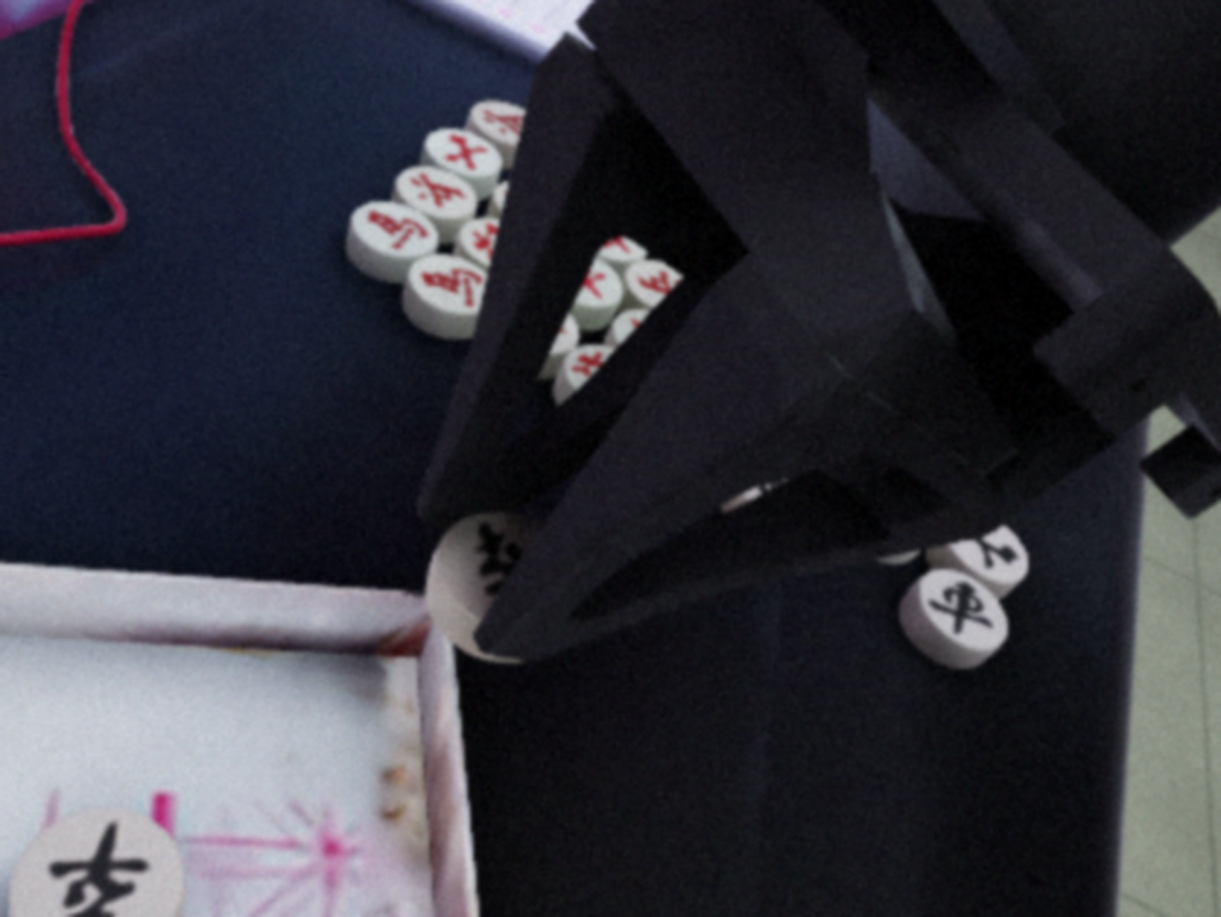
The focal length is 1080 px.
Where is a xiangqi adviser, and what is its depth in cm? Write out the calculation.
Pixel: (474, 167)
Edges: (429, 137), (495, 179)
Size in pixels = √((495 − 429)² + (179 − 137)²) = 78 px
True size ≈ 2.6 cm
Distance from the camera = focal length × true size ÷ size in pixels = 1080 × 2.6 ÷ 78 = 36.0 cm
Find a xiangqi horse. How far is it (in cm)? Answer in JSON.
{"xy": [381, 229], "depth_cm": 32.0}
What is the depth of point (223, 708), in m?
0.219
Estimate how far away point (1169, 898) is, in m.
1.217
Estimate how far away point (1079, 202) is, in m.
0.099
